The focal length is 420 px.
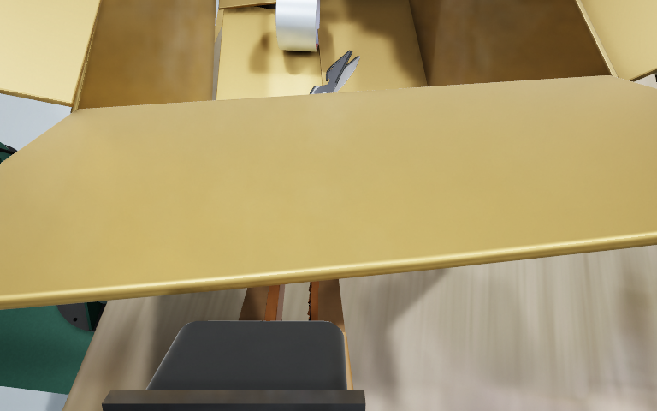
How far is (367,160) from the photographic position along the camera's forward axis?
5.68 inches

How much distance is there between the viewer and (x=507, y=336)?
0.421 m

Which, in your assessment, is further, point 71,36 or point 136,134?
point 71,36

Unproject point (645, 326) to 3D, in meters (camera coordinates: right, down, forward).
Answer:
(0.321, 0.123, 0.428)

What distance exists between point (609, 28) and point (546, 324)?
0.296 meters

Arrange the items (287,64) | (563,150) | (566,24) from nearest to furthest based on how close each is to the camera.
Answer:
(563,150) < (566,24) < (287,64)

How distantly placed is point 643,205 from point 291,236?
3.57 inches

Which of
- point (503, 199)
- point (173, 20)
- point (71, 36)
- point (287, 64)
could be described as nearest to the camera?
point (503, 199)

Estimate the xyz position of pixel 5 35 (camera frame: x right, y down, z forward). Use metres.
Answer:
(-0.158, -0.083, 0.207)

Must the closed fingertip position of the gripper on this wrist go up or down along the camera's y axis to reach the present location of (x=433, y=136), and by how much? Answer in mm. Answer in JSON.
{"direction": "up", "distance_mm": 41}

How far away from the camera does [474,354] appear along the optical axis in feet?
1.356

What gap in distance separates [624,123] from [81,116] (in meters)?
0.233

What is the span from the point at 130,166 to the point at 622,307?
1.593 feet

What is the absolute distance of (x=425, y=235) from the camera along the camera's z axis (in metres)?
0.104

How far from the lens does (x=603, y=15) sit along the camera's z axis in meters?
0.243

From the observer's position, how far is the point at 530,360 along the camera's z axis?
0.412 meters

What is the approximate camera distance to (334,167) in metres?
0.141

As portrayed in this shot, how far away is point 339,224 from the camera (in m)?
0.111

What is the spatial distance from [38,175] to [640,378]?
1.669 ft

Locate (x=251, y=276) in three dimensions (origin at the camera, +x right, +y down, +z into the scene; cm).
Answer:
(-1.7, 1.6, 9.5)

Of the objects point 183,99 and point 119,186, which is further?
point 183,99

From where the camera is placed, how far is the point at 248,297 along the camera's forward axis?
0.115 meters

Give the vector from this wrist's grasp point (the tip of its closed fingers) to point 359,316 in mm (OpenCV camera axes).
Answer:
(41, 97, 293)

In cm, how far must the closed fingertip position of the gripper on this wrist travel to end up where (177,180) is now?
4.6

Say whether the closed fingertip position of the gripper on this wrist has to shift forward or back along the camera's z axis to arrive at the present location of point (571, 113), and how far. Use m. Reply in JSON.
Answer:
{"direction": "forward", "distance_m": 0.037}

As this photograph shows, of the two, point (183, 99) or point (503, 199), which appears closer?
point (503, 199)

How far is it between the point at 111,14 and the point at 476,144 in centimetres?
23.5
